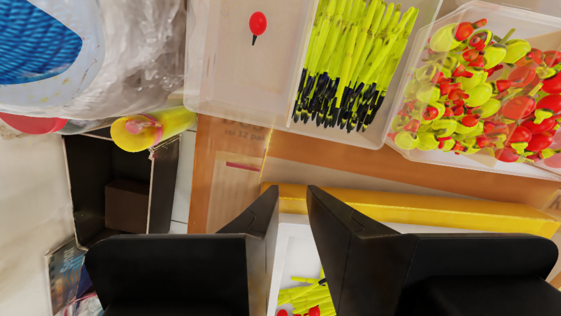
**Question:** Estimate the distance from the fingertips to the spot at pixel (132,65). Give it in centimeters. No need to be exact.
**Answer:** around 17 centimeters

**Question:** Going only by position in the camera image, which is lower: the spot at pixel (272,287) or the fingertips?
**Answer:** the spot at pixel (272,287)

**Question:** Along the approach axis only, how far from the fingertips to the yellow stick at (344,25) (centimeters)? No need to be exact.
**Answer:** around 4 centimeters

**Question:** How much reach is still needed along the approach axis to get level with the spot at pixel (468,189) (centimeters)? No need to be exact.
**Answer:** around 6 centimeters

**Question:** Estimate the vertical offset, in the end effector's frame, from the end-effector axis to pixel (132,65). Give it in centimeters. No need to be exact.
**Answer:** up 8 centimeters

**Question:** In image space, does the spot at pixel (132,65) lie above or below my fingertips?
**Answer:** above

